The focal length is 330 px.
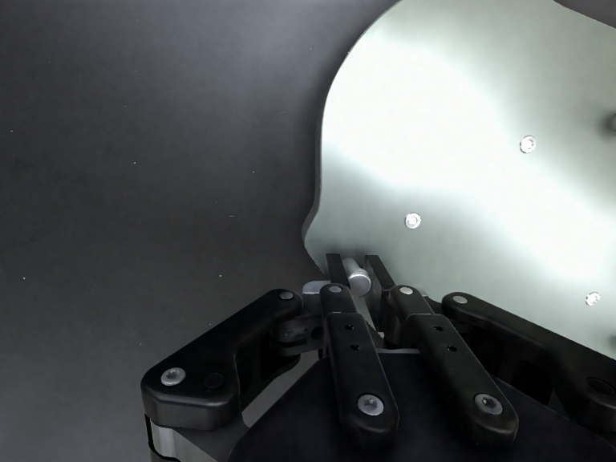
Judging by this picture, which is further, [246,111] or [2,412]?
[2,412]

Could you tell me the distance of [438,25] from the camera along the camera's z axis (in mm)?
149

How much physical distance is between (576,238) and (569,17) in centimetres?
11.1

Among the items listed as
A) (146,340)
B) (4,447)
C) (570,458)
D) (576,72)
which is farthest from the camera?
(4,447)

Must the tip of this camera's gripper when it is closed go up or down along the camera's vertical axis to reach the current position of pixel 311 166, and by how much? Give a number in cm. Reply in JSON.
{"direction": "up", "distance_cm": 5.9}

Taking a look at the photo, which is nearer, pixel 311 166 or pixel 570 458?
pixel 570 458

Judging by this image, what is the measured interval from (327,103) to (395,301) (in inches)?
3.65

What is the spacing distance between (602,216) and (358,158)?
0.464 ft

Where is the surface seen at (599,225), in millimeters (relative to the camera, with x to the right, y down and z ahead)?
(161, -3, 183)

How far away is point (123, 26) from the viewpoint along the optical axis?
6.67 inches

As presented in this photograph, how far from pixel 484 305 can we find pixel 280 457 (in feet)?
0.29

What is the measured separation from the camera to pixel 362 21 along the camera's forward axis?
0.563 ft

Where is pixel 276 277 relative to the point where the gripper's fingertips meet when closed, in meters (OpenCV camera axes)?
(-0.042, 0.008, 0.039)

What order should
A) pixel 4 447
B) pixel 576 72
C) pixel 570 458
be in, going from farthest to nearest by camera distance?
pixel 4 447
pixel 576 72
pixel 570 458

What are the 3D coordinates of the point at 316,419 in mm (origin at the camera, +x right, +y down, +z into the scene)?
(2, 41, 72)

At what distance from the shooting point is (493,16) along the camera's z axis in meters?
0.15

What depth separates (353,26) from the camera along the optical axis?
0.17 metres

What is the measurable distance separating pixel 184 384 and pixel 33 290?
0.19 meters

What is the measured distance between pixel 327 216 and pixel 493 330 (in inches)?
3.40

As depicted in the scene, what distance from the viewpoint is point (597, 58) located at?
16.0 cm

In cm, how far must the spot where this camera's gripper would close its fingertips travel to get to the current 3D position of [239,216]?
7.5

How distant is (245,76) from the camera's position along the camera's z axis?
17.7cm

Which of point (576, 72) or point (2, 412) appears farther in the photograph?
point (2, 412)

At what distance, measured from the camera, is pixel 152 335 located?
0.720 feet

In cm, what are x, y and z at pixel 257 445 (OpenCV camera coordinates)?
(-1.0, 4.3, 6.6)

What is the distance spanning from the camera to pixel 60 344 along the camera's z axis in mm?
219

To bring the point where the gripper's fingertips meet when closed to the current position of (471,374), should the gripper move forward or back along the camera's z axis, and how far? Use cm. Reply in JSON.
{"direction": "back", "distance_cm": 9.3}
